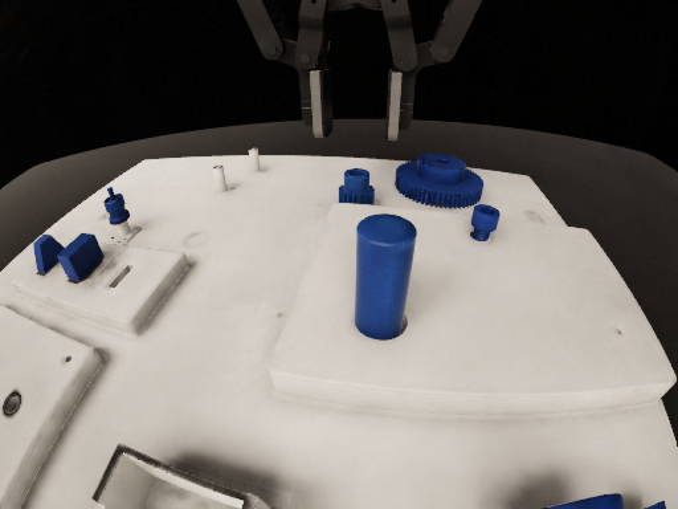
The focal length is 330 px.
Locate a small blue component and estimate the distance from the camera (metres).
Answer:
(121, 214), 0.168 metres

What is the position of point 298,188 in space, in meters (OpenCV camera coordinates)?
(-0.028, -0.045, 0.222)

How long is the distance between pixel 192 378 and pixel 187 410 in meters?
0.013

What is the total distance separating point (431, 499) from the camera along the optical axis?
0.069 m

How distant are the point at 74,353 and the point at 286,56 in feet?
0.557

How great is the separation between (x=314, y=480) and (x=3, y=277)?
0.790 feet

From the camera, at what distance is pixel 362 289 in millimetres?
91

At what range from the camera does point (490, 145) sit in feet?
1.118

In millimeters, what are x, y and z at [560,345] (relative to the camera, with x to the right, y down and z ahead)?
(76, 31, 92)

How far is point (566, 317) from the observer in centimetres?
10.2

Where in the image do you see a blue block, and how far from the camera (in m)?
(52, 247), 0.138 m

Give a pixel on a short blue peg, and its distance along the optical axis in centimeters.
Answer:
[387, 264], 8.2 centimeters

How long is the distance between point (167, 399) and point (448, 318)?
10.0 centimetres

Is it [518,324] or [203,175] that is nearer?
[518,324]

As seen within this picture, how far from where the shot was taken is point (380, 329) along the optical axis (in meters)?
0.097

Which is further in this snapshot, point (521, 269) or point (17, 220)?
point (17, 220)

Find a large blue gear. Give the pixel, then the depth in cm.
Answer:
(432, 180), 20.5 cm

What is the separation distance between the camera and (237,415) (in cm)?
9.1

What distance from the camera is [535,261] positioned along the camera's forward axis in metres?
0.130

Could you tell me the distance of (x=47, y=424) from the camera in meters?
0.070

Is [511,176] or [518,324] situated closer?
[518,324]
